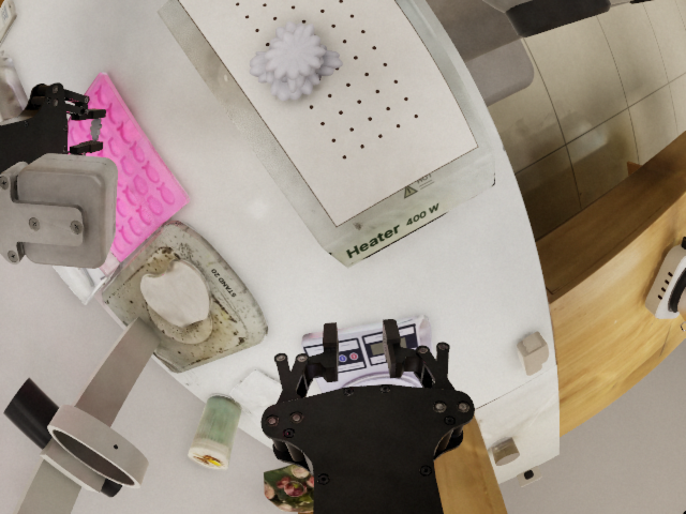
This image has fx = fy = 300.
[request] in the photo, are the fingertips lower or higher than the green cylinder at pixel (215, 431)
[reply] higher
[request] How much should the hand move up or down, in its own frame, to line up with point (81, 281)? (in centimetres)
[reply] 5.8 centimetres down
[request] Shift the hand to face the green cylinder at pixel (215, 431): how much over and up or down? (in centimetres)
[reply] 20.7 centimetres to the left and 29.5 centimetres down
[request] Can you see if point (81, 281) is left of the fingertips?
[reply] yes
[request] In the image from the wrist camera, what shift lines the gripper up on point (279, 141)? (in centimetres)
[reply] 4.2 centimetres to the left and 10.9 centimetres up
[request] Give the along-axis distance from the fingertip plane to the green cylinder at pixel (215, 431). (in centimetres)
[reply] 9.6 centimetres
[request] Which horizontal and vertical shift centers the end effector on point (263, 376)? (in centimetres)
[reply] 12.7 centimetres to the left and 22.5 centimetres down
